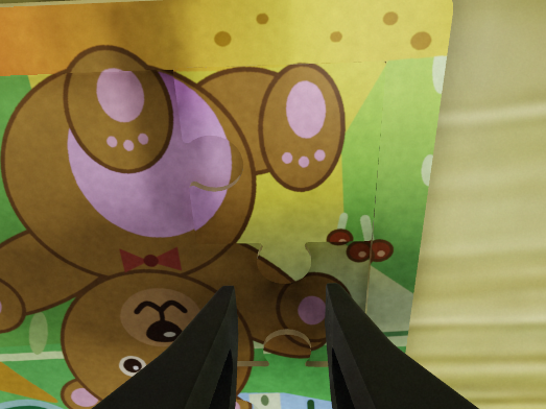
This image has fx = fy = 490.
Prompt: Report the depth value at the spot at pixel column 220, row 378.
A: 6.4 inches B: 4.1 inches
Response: B: 4.1 inches

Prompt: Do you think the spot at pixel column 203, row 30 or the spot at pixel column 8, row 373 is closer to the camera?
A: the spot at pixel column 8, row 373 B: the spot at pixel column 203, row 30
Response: B: the spot at pixel column 203, row 30

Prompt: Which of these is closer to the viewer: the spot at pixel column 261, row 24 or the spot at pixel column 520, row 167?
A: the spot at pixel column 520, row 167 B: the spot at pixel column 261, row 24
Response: B: the spot at pixel column 261, row 24

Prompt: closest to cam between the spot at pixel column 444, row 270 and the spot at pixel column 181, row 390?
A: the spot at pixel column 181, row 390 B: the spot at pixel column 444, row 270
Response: A: the spot at pixel column 181, row 390

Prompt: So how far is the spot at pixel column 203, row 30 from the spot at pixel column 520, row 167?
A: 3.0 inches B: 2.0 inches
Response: A: 3.0 inches

